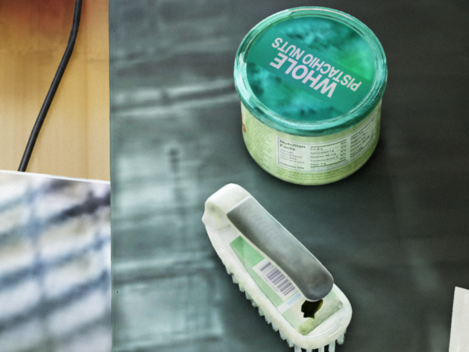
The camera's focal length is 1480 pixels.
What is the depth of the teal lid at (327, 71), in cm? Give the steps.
Physical span ≈ 8.8 cm
Endpoints: (234, 71), (387, 71)
Apparent span = 387 − 234 = 153 px
Depth = focal length × physical span ÷ apparent span = 1480 × 8.8 ÷ 153 = 85.1 cm
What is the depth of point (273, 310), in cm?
80.6
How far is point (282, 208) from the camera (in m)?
0.873
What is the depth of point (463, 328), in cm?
82.5
